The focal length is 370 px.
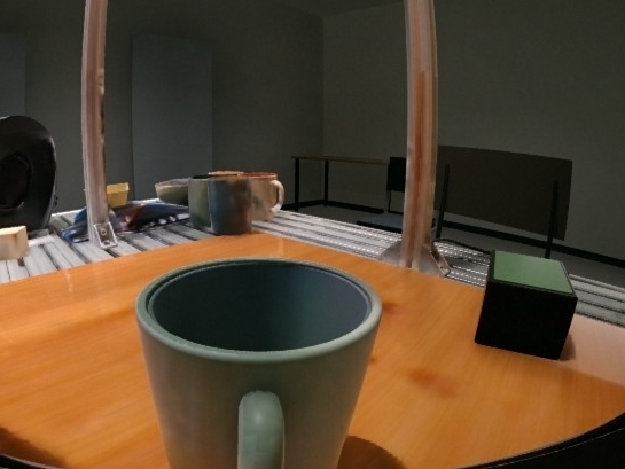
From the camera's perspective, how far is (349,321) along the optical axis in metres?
0.138

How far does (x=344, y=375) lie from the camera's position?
9.5cm

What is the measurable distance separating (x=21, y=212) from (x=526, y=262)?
748mm

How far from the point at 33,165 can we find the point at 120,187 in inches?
9.57

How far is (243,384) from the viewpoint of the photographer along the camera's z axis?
8.4 centimetres

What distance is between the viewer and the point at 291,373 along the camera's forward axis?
8.5 centimetres

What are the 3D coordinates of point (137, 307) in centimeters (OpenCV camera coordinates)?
(-5.3, 2.3, 10.2)

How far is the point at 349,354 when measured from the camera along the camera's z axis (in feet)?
0.306

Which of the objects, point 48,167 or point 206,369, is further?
point 48,167

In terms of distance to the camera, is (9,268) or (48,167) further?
(48,167)

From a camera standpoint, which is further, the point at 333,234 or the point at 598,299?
the point at 333,234

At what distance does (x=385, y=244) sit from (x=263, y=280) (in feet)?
1.442

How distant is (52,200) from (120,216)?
0.463 feet

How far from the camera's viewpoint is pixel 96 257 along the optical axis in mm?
452

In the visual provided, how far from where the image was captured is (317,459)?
104 millimetres

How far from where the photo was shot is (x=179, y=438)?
0.098 m

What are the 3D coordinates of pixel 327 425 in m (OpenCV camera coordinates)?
(0.006, 0.057, 0.100)
